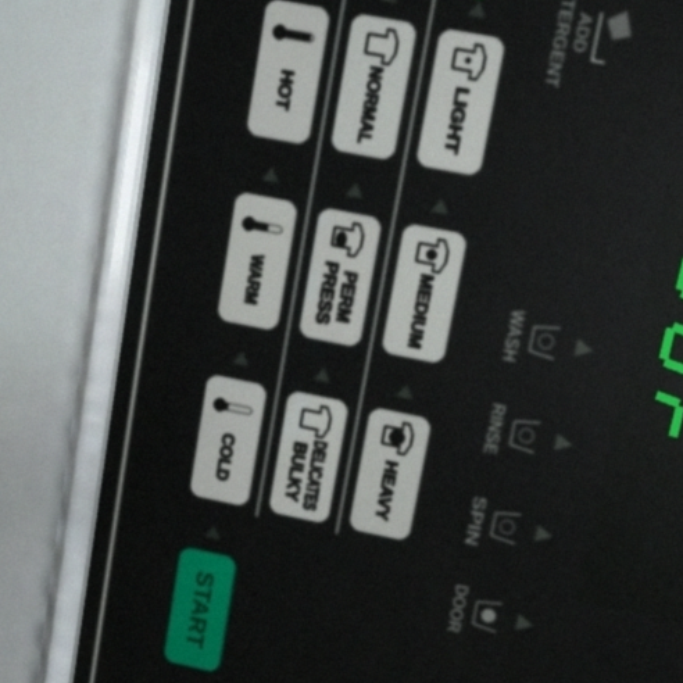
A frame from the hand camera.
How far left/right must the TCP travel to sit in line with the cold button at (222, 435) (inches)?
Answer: Left 1.4 inches.
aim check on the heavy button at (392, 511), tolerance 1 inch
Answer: No.
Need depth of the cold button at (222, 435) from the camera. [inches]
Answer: 7.4 inches.
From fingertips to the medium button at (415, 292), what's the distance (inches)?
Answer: 3.3 inches.
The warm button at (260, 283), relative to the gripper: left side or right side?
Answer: Left.
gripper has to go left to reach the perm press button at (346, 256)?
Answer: Yes.
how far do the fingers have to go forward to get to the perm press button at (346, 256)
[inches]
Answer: 3.4 inches.
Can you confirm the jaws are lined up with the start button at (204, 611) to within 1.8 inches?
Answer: No.
